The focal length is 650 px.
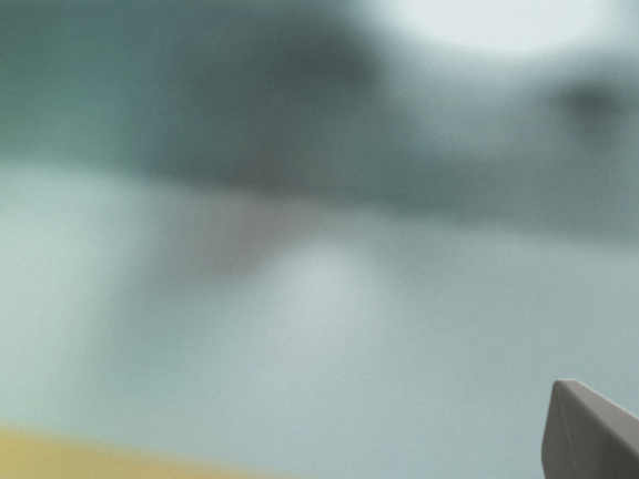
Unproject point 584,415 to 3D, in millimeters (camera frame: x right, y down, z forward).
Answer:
(31, 20, 74)

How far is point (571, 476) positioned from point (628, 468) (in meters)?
0.017

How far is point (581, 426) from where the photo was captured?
0.244 ft

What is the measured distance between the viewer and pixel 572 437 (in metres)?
0.077

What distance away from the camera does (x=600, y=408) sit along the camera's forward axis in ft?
0.238

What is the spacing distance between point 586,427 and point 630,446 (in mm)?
10

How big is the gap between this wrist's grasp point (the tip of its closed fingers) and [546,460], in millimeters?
40

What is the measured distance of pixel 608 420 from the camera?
6.9cm

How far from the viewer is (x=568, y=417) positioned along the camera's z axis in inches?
3.10

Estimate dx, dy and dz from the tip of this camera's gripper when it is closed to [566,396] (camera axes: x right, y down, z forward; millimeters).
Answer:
(39, -5, -10)

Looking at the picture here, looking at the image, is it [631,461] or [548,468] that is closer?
[631,461]

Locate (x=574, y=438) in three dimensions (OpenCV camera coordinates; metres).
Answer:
(0.031, 0.024, 0.077)

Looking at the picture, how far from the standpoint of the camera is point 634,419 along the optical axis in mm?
69

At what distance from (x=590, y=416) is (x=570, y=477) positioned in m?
0.012

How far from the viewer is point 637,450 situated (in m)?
0.062

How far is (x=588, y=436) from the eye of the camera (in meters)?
0.072

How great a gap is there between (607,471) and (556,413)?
0.016 m

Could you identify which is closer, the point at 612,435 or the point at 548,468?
the point at 612,435

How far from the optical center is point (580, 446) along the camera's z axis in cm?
7.5

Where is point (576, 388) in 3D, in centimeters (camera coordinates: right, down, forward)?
(3.2, 1.9, 7.9)
